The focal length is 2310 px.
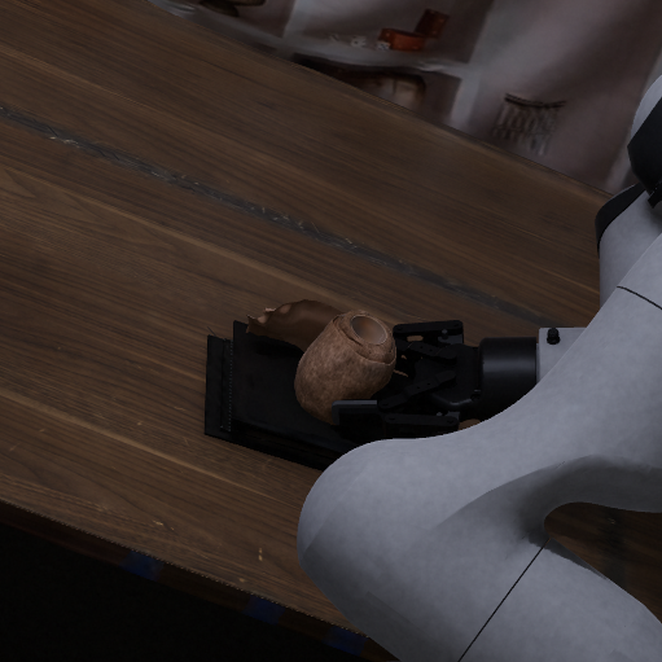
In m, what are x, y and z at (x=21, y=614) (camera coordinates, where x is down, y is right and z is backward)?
(0.349, -0.381, -2.841)

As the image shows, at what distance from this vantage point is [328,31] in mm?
2308

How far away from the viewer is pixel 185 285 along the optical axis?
2.004 metres

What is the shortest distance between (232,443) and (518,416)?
0.590 meters

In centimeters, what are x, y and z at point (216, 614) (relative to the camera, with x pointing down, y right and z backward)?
(36.6, -14.7, -298.3)

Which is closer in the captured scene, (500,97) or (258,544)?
(258,544)

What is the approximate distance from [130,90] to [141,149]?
3.47 inches

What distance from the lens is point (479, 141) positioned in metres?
2.382

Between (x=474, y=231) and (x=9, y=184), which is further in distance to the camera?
(x=474, y=231)

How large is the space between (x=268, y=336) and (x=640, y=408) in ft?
2.261

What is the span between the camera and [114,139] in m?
2.115

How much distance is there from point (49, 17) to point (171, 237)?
0.304m

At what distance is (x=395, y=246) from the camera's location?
218.1 centimetres

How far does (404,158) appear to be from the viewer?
7.542 ft

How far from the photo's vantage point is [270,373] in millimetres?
1923

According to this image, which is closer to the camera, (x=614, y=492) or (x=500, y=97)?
(x=614, y=492)

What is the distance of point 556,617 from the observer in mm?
1289
